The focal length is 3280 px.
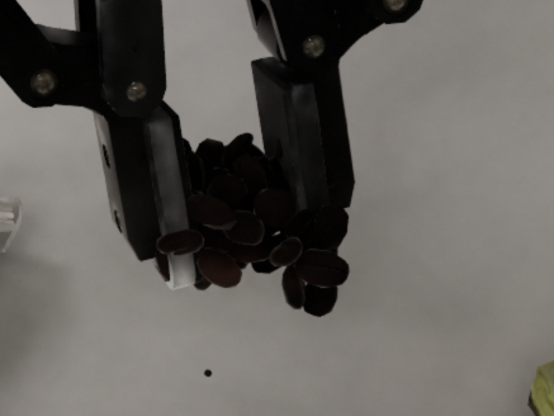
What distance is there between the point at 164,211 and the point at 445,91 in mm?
180

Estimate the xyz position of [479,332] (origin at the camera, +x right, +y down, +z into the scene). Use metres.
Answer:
(0.047, 0.029, 0.759)

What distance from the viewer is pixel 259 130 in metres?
0.807

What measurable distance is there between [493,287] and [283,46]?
140 millimetres

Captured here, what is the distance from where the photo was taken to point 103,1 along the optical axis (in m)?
0.634

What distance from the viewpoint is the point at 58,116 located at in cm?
81.1

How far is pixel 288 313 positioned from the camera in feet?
2.505

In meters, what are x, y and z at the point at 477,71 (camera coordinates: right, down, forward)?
(0.050, -0.034, 0.822)

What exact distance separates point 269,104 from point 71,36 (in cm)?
4.4

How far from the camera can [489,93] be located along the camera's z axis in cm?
81.6

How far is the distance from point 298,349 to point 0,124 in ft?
0.345

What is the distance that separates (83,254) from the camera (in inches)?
30.61

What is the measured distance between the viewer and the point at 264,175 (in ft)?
2.157

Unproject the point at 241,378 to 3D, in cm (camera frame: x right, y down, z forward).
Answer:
(-0.8, 3.9, 74.9)

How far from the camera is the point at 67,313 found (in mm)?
764

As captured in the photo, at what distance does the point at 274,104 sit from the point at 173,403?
110 millimetres

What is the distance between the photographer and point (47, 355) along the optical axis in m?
0.755
